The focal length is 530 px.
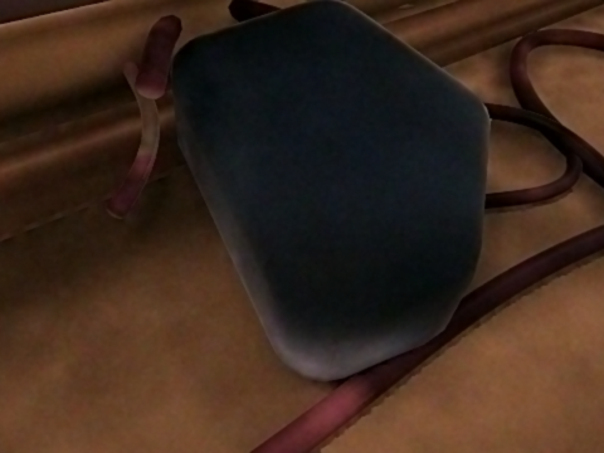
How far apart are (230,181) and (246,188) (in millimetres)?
11

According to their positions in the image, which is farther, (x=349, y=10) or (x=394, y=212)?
(x=349, y=10)

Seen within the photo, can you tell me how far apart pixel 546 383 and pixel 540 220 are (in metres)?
0.110

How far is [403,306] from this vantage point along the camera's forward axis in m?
0.195

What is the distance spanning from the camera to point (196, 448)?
21.3 cm

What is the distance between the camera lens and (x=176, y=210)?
30.1cm

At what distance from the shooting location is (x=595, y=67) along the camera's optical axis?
0.451 metres

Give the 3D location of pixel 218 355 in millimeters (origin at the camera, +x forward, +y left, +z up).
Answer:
(242, 38, -59)

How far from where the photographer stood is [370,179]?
0.216m

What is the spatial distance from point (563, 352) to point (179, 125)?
0.230 m

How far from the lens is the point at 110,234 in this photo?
0.938 feet

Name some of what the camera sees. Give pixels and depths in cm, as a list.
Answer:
- dark box (395,224): 20.0 cm

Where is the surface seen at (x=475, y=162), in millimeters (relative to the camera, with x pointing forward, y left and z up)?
(232, -77, 28)

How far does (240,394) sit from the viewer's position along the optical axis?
0.755ft

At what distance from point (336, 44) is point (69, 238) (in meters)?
0.176

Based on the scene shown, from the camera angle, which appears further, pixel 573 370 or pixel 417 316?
pixel 573 370

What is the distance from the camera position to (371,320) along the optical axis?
191 millimetres

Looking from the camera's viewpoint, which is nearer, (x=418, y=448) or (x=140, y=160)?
(x=418, y=448)
